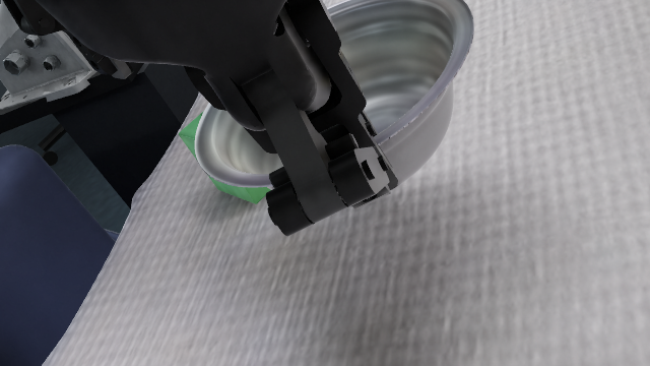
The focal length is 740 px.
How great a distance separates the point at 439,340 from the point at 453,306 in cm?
1.8

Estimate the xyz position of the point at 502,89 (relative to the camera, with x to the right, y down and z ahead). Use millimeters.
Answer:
(106, -55, 441)

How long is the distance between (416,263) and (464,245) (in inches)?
0.98

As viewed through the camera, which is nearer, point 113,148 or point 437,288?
point 437,288

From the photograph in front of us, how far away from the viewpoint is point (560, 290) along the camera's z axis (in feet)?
1.010

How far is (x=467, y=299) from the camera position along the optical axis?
328mm

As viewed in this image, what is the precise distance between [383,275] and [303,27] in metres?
0.201

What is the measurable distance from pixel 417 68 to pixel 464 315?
11.8 centimetres

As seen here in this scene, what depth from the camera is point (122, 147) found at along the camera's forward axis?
34.10 inches

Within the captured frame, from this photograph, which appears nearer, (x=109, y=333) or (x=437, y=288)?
(x=437, y=288)

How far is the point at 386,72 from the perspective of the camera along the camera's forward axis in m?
0.368

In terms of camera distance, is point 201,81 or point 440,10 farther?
point 440,10

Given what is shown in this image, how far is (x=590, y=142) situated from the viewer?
1.209 ft

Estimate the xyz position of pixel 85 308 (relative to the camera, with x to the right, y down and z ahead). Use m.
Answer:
(-0.153, 0.080, 0.474)

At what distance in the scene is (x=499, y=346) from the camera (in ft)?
0.987

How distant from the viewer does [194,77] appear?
19.2 cm

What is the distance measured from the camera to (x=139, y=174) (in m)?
0.889

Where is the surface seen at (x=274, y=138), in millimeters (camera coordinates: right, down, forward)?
(-12, -11, 176)

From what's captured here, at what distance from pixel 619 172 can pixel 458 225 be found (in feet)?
0.258

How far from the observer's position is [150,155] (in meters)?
0.866

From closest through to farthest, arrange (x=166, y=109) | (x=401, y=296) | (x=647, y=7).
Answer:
(x=401, y=296), (x=647, y=7), (x=166, y=109)

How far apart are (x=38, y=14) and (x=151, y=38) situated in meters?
0.261

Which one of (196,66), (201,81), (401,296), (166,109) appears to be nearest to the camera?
(196,66)
